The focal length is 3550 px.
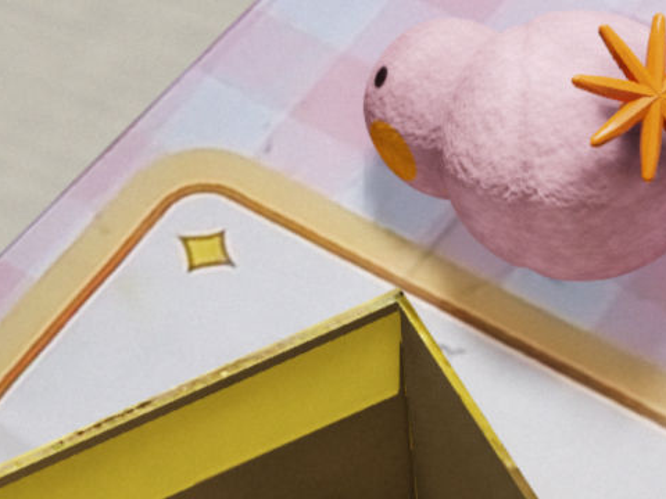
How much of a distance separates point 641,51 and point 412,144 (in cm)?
6.3

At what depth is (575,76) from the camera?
0.827m

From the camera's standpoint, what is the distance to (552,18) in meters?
0.867

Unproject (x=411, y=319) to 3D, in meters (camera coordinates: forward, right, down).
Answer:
(0.739, 0.016, 0.015)

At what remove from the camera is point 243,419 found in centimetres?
73.9

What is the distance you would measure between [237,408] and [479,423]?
0.171ft

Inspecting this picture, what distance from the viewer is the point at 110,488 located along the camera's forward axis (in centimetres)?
73.2

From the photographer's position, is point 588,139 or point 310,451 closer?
point 310,451

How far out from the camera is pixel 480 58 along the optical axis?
2.843ft

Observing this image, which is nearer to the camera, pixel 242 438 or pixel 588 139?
pixel 242 438

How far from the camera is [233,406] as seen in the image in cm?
73.7

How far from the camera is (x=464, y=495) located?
2.490ft

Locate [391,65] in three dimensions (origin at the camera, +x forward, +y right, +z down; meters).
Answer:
(0.884, 0.015, -0.046)

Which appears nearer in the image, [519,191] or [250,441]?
[250,441]

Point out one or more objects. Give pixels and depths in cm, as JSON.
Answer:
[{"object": "small pink plush toy", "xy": [490, 125], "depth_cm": 85.1}]

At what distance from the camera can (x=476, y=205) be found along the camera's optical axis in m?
0.857

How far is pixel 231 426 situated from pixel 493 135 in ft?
0.466
